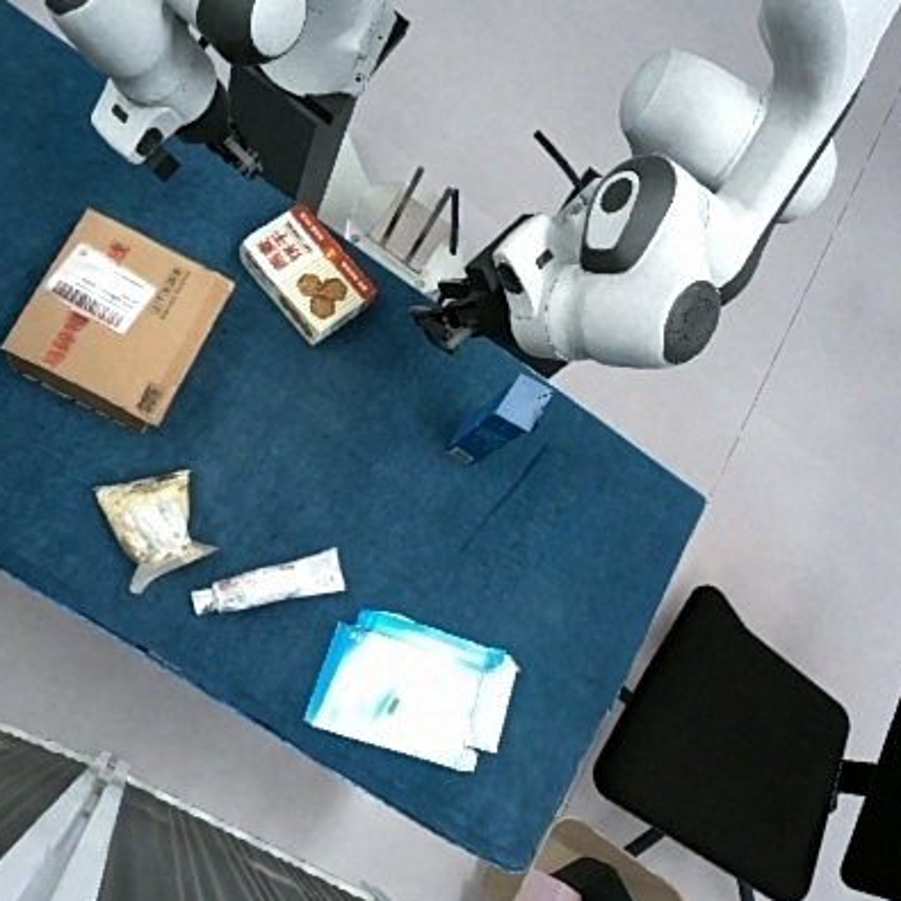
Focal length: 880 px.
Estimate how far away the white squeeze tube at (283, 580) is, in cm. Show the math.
Real span ≈ 15.9 cm
Endpoints: (214, 597), (339, 568)
Apparent span = sqrt((339 - 214)^2 + (597 - 568)^2) = 128 px
Distance from the camera = focal length * real span / apparent span = 880 * 15.9 / 128 = 109.3 cm
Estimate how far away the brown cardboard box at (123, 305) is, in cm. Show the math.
Real span ≈ 20.8 cm
Endpoints: (72, 399), (157, 244)
Apparent span = sqrt((157 - 72)^2 + (399 - 244)^2) = 177 px
Distance from the camera = focal length * real span / apparent span = 880 * 20.8 / 177 = 103.4 cm
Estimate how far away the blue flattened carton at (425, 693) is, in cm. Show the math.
Real span ≈ 24.0 cm
Endpoints: (326, 660), (504, 719)
Apparent span = sqrt((504 - 326)^2 + (719 - 660)^2) = 188 px
Distance from the camera = focal length * real span / apparent span = 880 * 24.0 / 188 = 112.3 cm
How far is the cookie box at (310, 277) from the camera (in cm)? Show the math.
Real span ≈ 15.4 cm
Endpoints: (266, 225), (346, 321)
Apparent span = sqrt((346 - 266)^2 + (321 - 225)^2) = 125 px
Distance from the camera = focal length * real span / apparent span = 880 * 15.4 / 125 = 108.4 cm
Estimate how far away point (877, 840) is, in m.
1.392
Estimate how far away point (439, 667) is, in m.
1.125
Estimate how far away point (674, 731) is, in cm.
149.4
